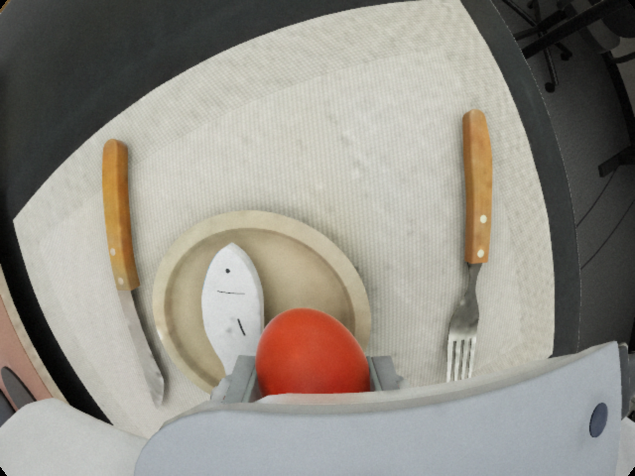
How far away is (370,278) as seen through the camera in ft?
0.503

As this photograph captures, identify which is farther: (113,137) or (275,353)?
(113,137)

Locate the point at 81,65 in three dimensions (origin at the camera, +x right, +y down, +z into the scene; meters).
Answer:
(-0.192, -0.140, 0.127)

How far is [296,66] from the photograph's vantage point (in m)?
0.134

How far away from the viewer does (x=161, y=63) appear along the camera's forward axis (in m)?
0.132

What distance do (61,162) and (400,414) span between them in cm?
25.4

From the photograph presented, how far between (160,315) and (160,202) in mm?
68

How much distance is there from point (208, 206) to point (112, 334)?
0.135m

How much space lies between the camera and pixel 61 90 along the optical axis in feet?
0.422

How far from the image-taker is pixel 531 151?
0.473ft

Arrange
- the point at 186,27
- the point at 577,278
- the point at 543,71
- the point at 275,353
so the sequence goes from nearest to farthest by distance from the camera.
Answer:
the point at 275,353, the point at 186,27, the point at 577,278, the point at 543,71

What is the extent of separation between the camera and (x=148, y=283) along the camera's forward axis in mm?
152

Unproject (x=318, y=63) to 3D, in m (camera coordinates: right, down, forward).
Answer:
(0.001, -0.101, 0.134)

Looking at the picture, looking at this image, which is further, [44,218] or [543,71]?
[543,71]

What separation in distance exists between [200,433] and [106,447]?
55 mm

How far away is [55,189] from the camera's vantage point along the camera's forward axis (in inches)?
5.51

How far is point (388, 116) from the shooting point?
0.458ft
